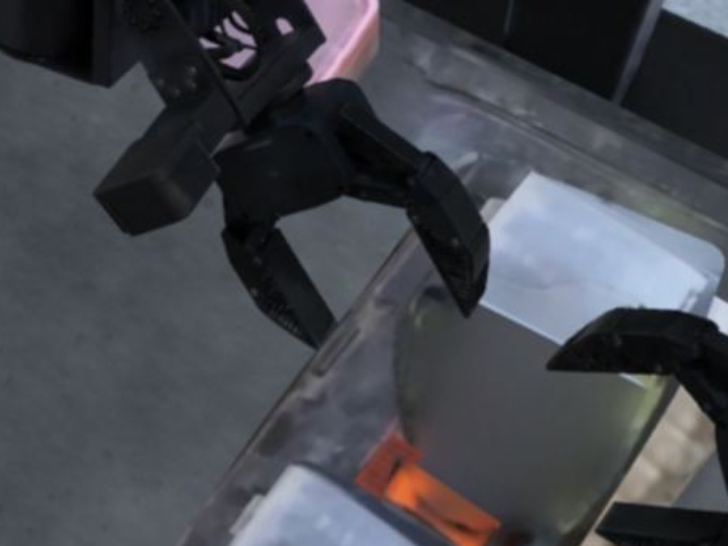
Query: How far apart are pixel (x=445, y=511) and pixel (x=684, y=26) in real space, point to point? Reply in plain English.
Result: They're about 1357 mm apart.
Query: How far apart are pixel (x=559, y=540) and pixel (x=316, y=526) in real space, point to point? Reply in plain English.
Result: They're about 134 mm apart.
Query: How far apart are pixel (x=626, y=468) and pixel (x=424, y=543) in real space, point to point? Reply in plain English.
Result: They're about 121 mm apart.
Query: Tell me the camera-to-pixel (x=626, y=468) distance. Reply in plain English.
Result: Looks like 809 mm.
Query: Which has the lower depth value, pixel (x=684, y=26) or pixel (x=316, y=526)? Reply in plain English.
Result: The nearer one is pixel (x=316, y=526).
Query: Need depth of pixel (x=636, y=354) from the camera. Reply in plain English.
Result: It's roughly 748 mm from the lens.
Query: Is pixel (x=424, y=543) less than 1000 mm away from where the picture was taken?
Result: yes
